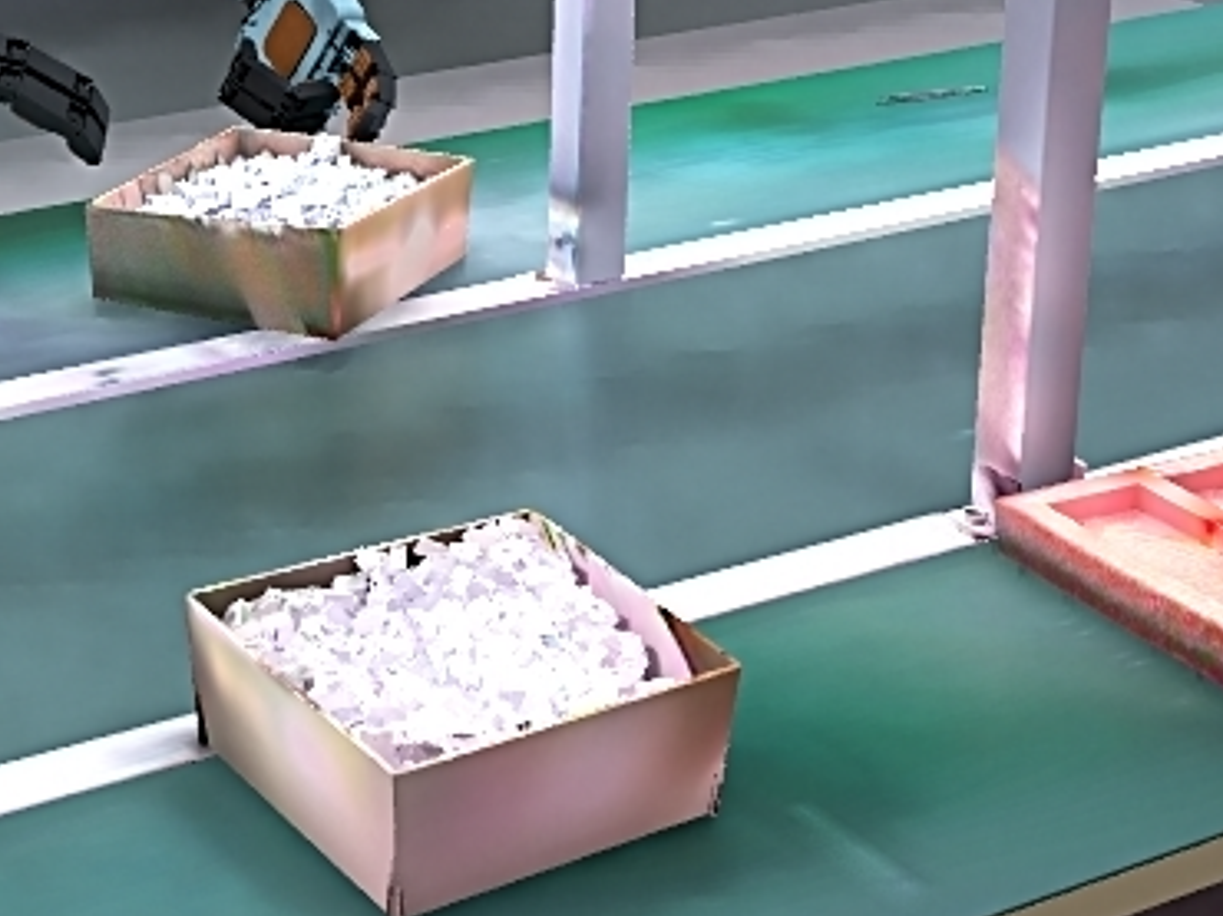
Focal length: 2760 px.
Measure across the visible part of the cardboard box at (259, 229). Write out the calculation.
Physical span ≈ 28.8 cm
Edge pixels: (86, 206), (465, 257)
Span in pixels = √((465 - 86)² + (257 - 206)²) = 382 px
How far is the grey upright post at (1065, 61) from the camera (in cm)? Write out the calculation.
Physical span ≈ 5.6 cm
Edge pixels: (1001, 56), (1106, 65)
Span in pixels = √((1106 - 1001)² + (65 - 56)²) = 105 px
Distance from the camera = focal length × physical span / span in pixels = 2760 × 5.6 / 105 = 147.2 cm
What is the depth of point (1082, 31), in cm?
151.6
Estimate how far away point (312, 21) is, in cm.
220.1
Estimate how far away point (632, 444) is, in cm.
173.1
